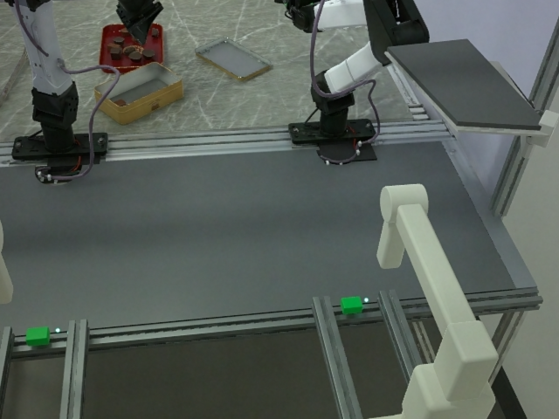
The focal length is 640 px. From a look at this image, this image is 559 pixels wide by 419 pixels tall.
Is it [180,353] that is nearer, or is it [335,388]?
[335,388]

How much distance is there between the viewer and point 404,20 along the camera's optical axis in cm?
121.6

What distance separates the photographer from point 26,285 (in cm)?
114.4

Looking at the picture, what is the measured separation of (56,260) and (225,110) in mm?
581

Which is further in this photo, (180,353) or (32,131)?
(180,353)

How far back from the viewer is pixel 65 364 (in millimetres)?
994

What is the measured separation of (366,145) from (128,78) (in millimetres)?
611

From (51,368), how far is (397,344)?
48.32 inches

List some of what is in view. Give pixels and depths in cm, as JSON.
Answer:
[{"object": "shallow rectangular tray", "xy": [231, 63], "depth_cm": 173.2}]

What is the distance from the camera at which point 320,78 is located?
1.402 m

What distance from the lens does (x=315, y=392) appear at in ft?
6.135

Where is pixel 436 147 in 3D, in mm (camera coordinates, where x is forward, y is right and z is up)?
(1495, 365, 143)

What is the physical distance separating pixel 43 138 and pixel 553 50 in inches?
40.59

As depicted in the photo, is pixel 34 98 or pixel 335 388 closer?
pixel 335 388

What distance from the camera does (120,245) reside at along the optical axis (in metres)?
1.225

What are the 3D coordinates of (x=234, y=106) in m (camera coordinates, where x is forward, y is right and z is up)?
(1.582, -0.111, 0.253)

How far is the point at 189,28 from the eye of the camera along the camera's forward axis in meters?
1.865

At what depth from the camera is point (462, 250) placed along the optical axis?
1.262m
